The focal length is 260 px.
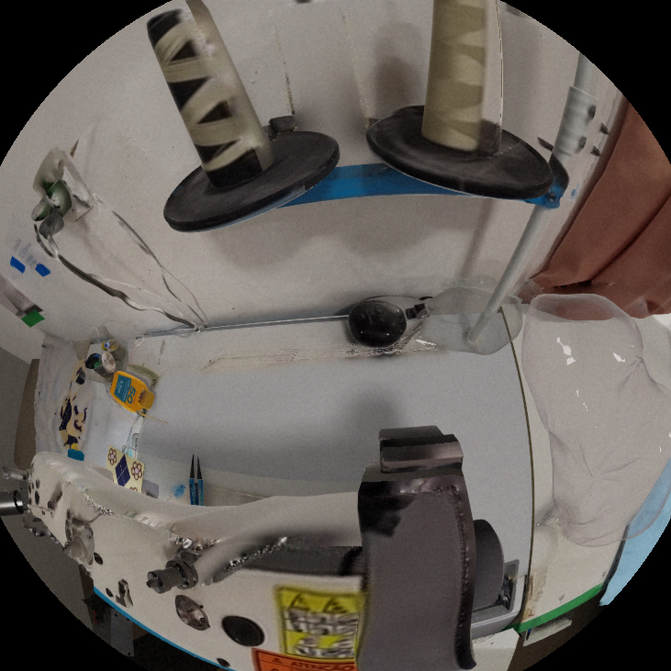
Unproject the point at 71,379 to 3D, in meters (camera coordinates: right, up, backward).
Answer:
(-0.691, -0.109, -0.424)

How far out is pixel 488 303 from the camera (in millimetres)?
272

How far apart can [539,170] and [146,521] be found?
0.335m

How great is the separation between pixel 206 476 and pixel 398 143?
17.46 inches

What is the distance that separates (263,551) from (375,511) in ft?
0.213

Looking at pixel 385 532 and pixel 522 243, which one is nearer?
pixel 385 532

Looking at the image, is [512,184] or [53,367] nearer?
[512,184]

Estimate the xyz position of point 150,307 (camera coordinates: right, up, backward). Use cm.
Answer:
(-27.1, 4.2, -31.4)

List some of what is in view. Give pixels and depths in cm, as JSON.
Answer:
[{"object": "large translucent plastic bag", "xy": [578, 349], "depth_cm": 16.9}, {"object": "beige thread cone", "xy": [458, 108], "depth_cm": 8.3}]

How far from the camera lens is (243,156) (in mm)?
111

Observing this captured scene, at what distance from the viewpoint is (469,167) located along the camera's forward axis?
9.9 cm

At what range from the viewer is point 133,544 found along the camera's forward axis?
99mm

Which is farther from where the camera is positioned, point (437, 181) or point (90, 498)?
point (90, 498)

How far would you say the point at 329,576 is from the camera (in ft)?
0.294

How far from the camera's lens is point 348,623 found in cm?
7.1

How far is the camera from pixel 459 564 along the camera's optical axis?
0.082 m

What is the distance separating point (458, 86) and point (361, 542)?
23.0cm

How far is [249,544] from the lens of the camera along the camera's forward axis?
0.106m
